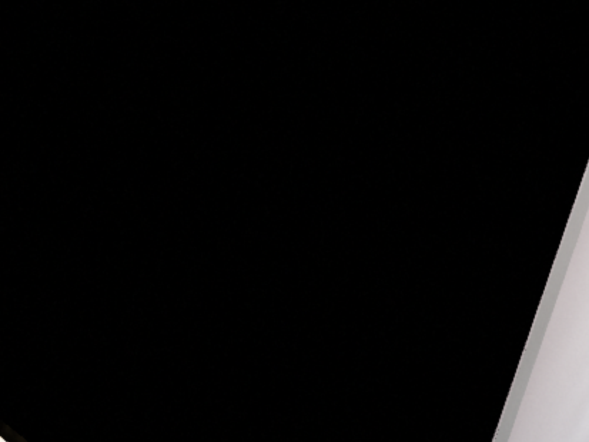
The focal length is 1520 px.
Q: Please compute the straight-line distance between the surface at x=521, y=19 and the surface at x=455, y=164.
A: 0.26 metres
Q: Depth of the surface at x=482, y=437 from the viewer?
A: 2.33 metres
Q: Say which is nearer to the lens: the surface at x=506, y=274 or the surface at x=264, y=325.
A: The surface at x=506, y=274
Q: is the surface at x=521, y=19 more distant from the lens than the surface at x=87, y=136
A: No
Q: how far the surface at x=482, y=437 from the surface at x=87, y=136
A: 0.88 metres
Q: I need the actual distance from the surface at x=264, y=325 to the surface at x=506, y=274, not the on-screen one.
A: 0.54 metres
